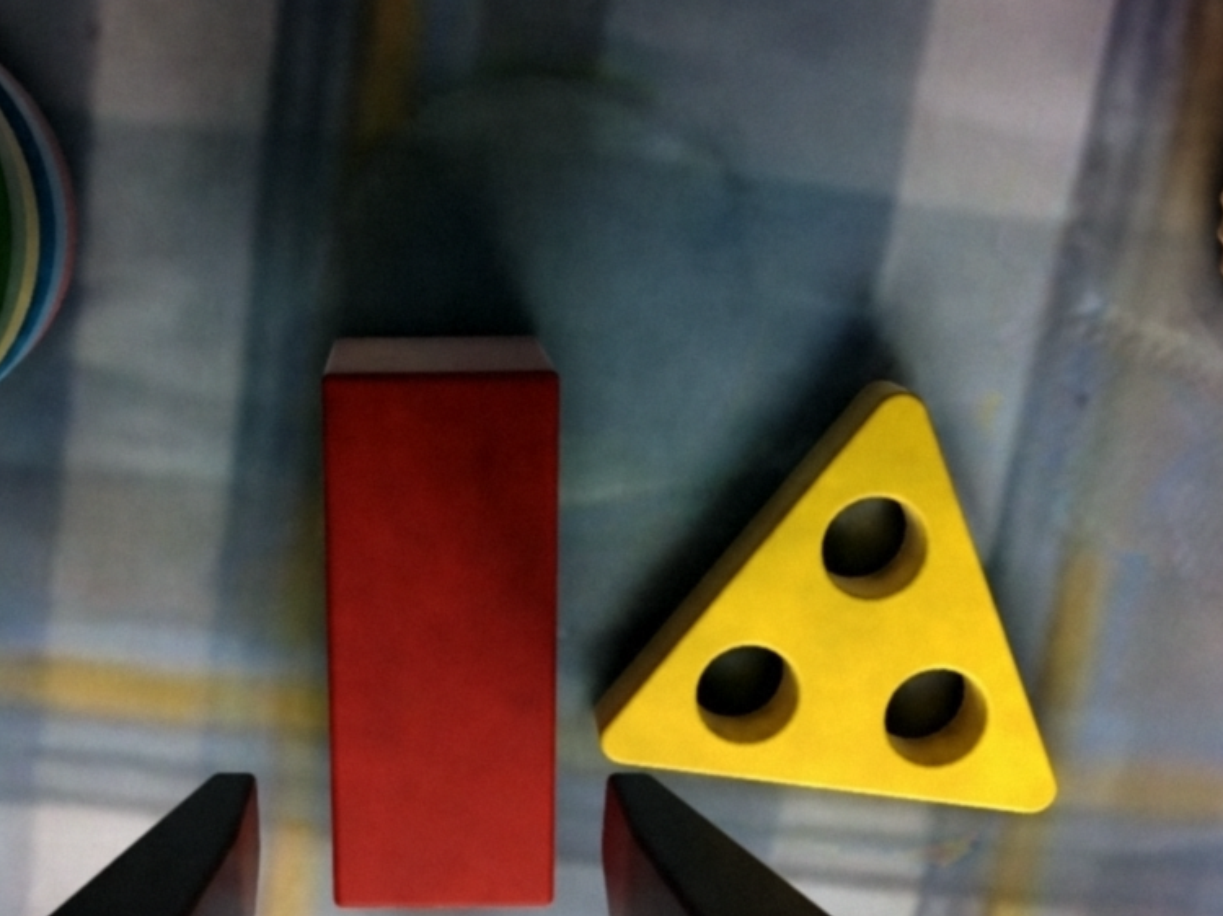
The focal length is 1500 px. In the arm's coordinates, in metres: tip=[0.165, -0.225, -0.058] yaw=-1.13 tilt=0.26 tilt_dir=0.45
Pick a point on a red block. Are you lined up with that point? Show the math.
Red block: at (418, 551)
Going straight down, the gripper lands at: (429, 756)
Offset right in the picture ≈ -0.002 m
Offset up in the picture ≈ 0.022 m
Picture right, in the arm's axes = (cos(yaw), sin(yaw)) = (cos(-1.13), sin(-1.13)) = (0.427, -0.904)
Picture up, in the arm's axes = (-sin(yaw), cos(yaw)) = (0.904, 0.427)
Move = offset right · picture right + offset up · picture up = -0.002 · (0.427, -0.904) + 0.022 · (0.904, 0.427) = (0.019, 0.011) m
Target = tip + move = (0.165, -0.225) + (0.019, 0.011) = (0.184, -0.214) m
Length of the move = √(0.019² + 0.011²) = 0.022 m
Lined up (within 0.02 m)? 0.022 ≥ 0.02, so no
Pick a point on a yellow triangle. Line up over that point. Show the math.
Yellow triangle: at (988, 763)
Going straight down, the gripper lands at: (429, 756)
Offset right in the picture ≈ 0.065 m
Offset up in the picture ≈ -0.010 m
Picture right, in the arm's axes = (cos(yaw), sin(yaw)) = (cos(-1.13), sin(-1.13)) = (0.427, -0.904)
Picture up, in the arm's axes = (-sin(yaw), cos(yaw)) = (0.904, 0.427)
Move = offset right · picture right + offset up · picture up = 0.065 · (0.427, -0.904) + (-0.010) · (0.904, 0.427) = (0.019, -0.063) m
Target = tip + move = (0.165, -0.225) + (0.019, -0.063) = (0.184, -0.288) m
Length of the move = √(0.019² + (-0.063)²) = 0.066 m
Lined up before moving (within 0.02 m)? 0.066 ≥ 0.02, so no
